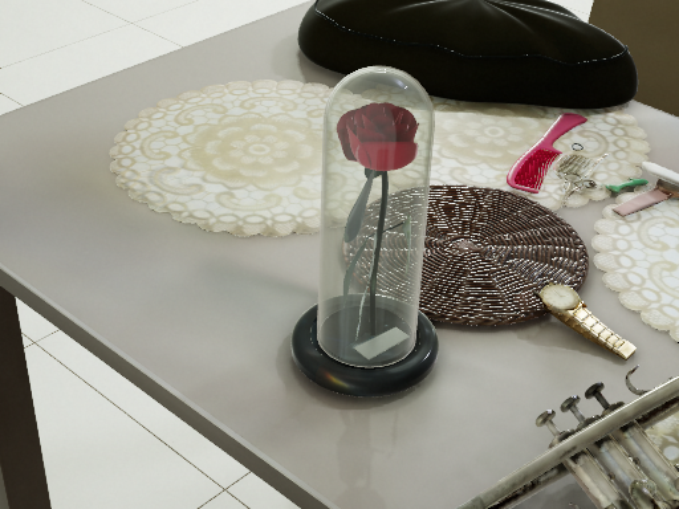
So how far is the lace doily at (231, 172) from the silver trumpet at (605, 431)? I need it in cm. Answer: 58.3
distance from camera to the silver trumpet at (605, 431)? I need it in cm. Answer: 84.6
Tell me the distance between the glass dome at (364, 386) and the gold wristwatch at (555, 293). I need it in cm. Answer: 21.8
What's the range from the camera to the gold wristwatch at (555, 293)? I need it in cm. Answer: 105.9
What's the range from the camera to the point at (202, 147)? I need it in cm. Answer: 132.4
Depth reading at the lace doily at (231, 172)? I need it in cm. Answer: 127.8
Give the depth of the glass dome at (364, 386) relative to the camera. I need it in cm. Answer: 96.4
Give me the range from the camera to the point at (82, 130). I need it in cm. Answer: 135.6
